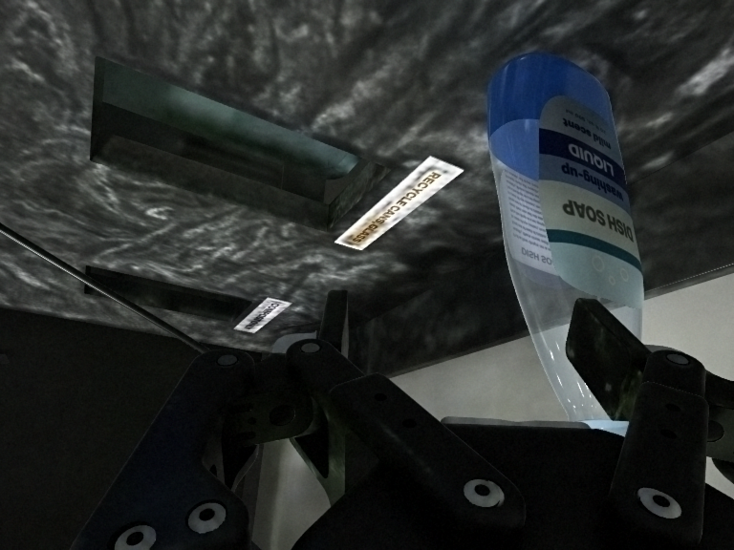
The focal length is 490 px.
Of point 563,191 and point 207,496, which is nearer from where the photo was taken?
point 207,496

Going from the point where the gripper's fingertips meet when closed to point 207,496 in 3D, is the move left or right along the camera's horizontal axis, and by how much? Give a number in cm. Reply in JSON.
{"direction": "left", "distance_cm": 5.5}

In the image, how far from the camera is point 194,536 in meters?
0.068

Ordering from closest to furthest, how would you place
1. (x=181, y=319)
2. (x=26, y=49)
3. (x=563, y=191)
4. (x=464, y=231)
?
(x=563, y=191) → (x=26, y=49) → (x=464, y=231) → (x=181, y=319)

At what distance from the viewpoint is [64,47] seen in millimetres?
322

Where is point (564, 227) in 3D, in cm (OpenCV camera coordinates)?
(10.2, -2.4, 25.3)

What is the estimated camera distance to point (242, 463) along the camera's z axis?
11.3 centimetres

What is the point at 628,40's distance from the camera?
29.6 centimetres

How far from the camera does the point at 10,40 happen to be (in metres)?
0.319

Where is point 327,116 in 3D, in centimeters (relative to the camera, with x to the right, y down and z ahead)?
(-3.0, -12.0, 36.9)

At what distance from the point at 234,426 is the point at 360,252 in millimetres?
470

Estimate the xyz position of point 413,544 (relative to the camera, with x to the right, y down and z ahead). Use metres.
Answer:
(0.007, 0.039, 0.071)

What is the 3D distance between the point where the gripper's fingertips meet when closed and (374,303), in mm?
559

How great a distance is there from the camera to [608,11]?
0.917ft

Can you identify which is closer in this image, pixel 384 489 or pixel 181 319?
pixel 384 489

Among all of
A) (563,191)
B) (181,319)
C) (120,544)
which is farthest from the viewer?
(181,319)

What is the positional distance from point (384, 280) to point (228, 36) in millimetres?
392

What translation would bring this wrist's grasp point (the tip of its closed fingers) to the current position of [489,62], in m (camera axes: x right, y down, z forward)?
(0.049, -0.149, 0.144)

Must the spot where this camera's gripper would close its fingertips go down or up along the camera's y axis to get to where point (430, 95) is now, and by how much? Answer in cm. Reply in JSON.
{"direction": "up", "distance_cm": 13.8}

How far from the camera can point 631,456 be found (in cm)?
8.0

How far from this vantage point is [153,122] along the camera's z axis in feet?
2.448

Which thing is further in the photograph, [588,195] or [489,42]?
[489,42]

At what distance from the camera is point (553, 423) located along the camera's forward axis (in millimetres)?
99

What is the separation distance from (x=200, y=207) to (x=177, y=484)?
1.505 ft

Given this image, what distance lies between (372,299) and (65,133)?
1.419ft

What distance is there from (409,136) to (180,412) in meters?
0.329

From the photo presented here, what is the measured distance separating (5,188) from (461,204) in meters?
0.451
